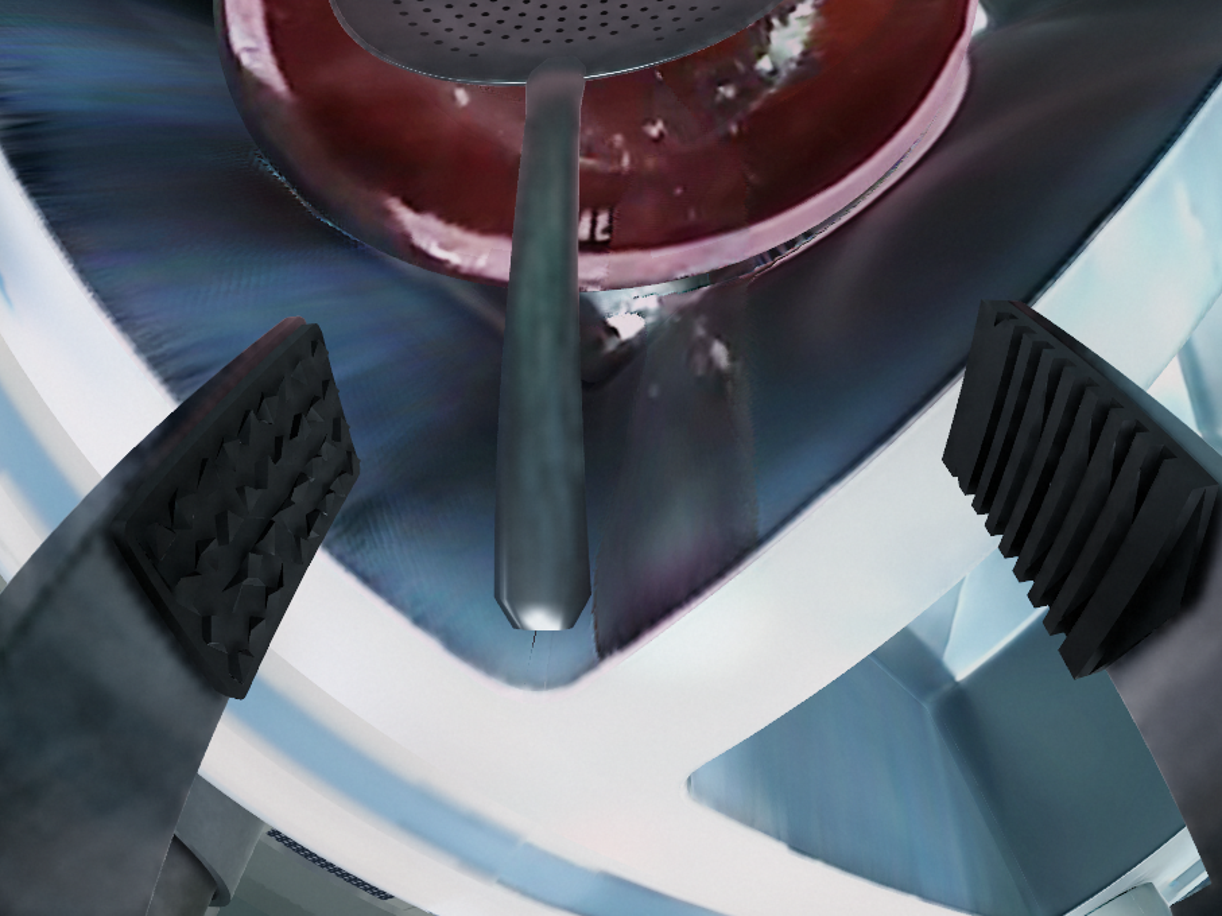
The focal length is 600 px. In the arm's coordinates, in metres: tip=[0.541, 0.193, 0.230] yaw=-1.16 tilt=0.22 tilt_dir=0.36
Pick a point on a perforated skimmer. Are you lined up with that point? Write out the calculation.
Perforated skimmer: at (582, 3)
Spot straight below the gripper: (639, 257)
Error right in the picture ≈ -0.031 m
Error up in the picture ≈ 0.156 m
Picture right, in the arm's axes = (cos(yaw), sin(yaw)) = (cos(-1.16), sin(-1.16)) = (0.399, -0.917)
Picture up, in the arm's axes = (-sin(yaw), cos(yaw)) = (0.917, 0.399)
Move = error right × picture right + error up × picture up = -0.031 × (0.399, -0.917) + 0.156 × (0.917, 0.399) = (0.131, 0.091) m
New position = tip + move = (0.541, 0.193) + (0.131, 0.091) = (0.672, 0.284) m
Length of the move = √(0.131² + 0.091²) = 0.160 m
Lined up (within 0.02 m)? 0.160 ≥ 0.02, so no
